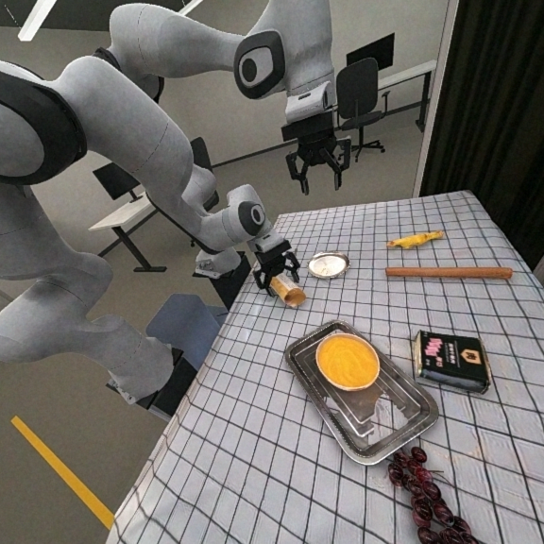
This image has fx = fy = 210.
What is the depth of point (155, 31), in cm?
42.6
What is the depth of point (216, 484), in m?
0.405
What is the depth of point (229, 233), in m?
0.510
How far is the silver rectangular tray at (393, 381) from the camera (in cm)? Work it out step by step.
Actual size ≈ 18.6 cm
Opposite edges: (319, 414), (394, 362)
Size in the image = sqrt((394 - 319)^2 + (414 - 362)^2) = 91 px
Distance from the camera = focal length * actual size / size in the image = 210 * 18.6 / 91 = 42.9 cm
